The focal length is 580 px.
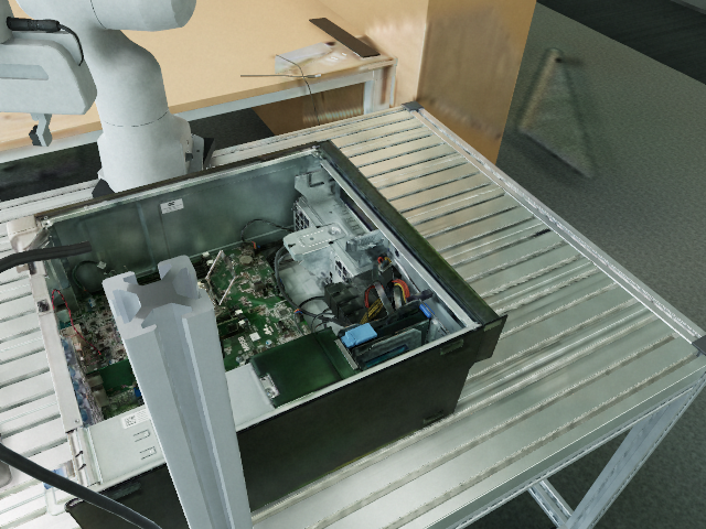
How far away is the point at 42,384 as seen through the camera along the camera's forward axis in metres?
0.765

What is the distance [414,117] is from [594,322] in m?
0.643

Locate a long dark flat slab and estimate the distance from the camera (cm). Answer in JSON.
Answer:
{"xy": [367, 52], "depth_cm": 163.5}

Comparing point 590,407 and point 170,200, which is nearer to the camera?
point 590,407

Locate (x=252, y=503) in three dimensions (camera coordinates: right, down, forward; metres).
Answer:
(-0.111, 0.262, 0.640)

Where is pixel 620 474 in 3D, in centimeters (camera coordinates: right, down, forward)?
(50.1, 39.3, 109.1)

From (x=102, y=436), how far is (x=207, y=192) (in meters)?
0.416

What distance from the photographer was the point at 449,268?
0.708m

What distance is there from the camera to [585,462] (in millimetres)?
1580

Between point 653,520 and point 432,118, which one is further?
point 653,520

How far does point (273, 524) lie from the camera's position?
2.122 feet

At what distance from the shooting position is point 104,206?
0.771m

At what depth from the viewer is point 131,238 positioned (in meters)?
0.842

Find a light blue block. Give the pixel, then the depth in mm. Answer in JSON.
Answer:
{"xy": [368, 335], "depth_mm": 633}

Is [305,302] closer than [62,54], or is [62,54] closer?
[62,54]

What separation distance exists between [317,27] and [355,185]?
1.132m

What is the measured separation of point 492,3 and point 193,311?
1.592 meters

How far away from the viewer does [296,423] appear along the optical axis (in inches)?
22.66

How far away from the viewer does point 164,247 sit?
87.4 cm
